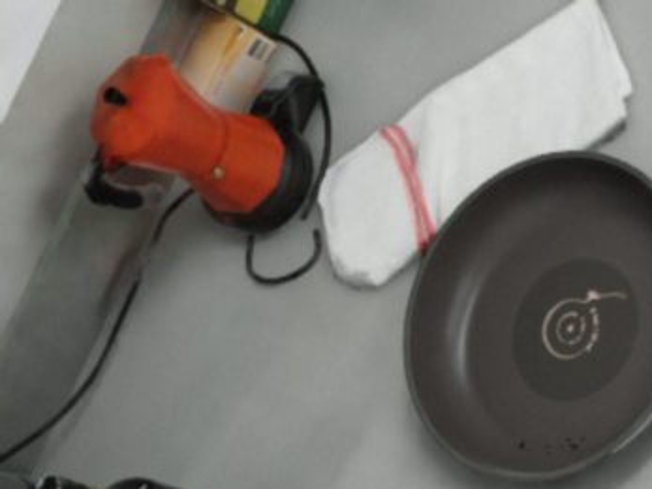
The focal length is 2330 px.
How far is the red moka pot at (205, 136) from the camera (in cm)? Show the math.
Real size: about 19.2 cm
Opposite edges: (90, 131), (275, 134)
Apparent size = sqrt((275 - 90)^2 + (134 - 131)^2) = 185 px
Depth = focal length * real size / apparent size = 2330 * 19.2 / 185 = 241.8 cm
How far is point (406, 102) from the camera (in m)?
2.350
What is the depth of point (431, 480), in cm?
221.6
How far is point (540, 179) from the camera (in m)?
2.196
